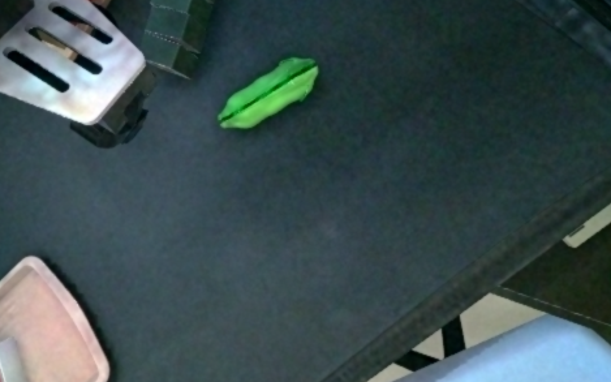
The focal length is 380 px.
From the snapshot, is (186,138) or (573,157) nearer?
(573,157)

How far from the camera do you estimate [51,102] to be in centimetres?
15.3

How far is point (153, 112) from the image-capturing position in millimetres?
339

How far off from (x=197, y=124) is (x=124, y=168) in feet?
0.285

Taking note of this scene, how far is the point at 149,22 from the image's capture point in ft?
0.970

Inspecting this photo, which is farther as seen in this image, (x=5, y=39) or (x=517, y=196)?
(x=517, y=196)

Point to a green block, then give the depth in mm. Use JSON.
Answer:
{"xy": [183, 26], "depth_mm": 291}

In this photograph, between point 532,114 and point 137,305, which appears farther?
point 137,305

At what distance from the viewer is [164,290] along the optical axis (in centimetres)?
34.3

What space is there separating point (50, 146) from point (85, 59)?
0.247m

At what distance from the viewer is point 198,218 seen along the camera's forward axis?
0.335 meters

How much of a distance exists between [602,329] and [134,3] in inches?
22.37

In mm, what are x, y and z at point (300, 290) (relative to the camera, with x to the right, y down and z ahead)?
(-6, 83, 323)

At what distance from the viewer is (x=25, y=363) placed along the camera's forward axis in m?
0.364

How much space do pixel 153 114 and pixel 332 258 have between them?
0.693ft

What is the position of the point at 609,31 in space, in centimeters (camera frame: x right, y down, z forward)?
(21.1, -11.3, 28.5)

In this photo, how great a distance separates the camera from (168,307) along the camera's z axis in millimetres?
342

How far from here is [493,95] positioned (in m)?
0.296
